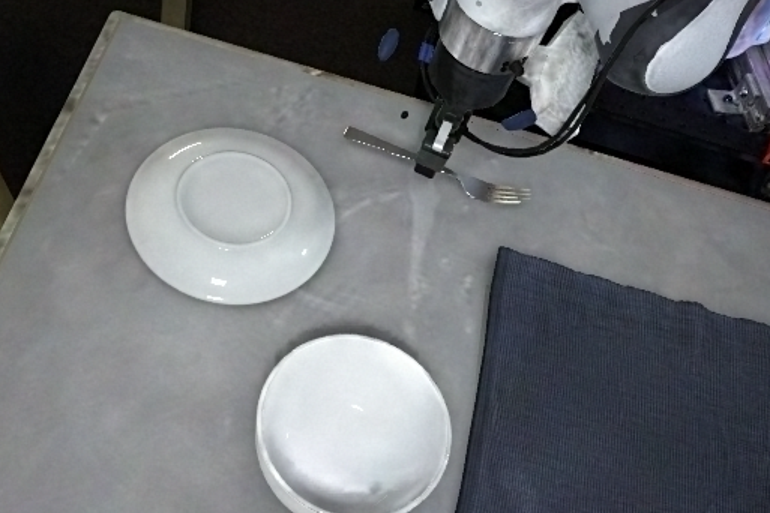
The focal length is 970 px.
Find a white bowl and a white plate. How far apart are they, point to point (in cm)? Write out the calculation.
White bowl: pixel (375, 452), depth ≈ 81.2 cm
White plate: pixel (236, 246), depth ≈ 86.9 cm
Offset across the image ≈ 21.1 cm
Depth offset = 86.9 - 81.2 = 5.7 cm
Straight-line distance = sqrt(offset across the image^2 + depth offset^2) = sqrt(21.1^2 + 5.7^2) = 21.9 cm
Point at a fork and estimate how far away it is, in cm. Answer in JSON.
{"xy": [478, 189], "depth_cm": 99.2}
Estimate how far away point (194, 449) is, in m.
0.789
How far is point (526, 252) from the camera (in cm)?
96.3
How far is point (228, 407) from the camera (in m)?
0.814
